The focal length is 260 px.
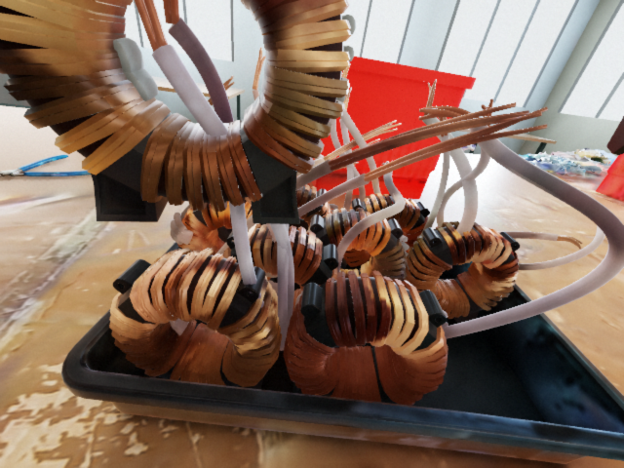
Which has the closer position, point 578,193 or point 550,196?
point 578,193

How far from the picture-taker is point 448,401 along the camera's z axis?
22.2cm

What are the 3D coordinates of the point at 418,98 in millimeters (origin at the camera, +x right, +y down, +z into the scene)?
(218, -275, 524)

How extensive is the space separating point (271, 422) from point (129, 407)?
3.87 inches

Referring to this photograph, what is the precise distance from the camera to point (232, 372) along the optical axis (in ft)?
0.57

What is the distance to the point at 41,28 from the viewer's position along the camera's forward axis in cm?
6.6

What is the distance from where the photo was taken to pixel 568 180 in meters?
1.10

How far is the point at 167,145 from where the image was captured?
90 mm

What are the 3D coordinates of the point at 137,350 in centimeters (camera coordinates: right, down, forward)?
(-11.1, 7.5, 16.4)

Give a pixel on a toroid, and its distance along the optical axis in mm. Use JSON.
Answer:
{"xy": [458, 297], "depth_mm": 283}

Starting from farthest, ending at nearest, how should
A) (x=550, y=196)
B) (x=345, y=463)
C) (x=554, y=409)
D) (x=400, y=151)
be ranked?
(x=550, y=196) → (x=400, y=151) → (x=554, y=409) → (x=345, y=463)

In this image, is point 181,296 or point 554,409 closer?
point 181,296

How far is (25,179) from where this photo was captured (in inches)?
18.50

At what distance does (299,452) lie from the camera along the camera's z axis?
0.595 feet

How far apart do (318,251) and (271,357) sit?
0.264 ft

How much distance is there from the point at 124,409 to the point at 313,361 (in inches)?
5.55

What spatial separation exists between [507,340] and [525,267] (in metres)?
0.08

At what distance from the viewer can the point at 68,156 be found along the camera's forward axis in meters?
0.59
